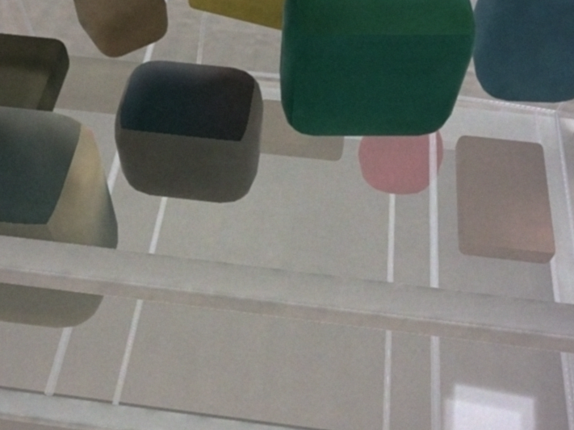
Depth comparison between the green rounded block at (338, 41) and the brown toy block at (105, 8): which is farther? brown toy block
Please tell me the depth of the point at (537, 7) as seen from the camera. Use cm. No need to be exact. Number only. 16
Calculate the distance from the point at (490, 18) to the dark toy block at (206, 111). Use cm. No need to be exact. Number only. 7
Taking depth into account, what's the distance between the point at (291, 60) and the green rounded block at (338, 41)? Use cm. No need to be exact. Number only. 1
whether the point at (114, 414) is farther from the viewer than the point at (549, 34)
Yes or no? no
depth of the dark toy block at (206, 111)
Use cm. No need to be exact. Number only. 14
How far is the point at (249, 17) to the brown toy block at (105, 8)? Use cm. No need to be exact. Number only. 4
